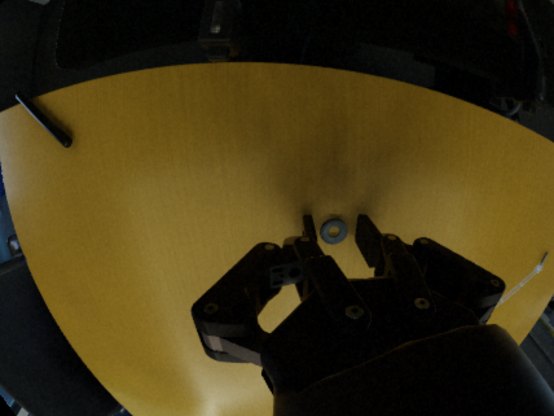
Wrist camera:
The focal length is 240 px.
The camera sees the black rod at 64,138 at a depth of 0.140 m.
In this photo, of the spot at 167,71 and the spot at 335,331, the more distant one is the spot at 167,71.
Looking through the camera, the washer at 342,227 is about 0.165 m away.
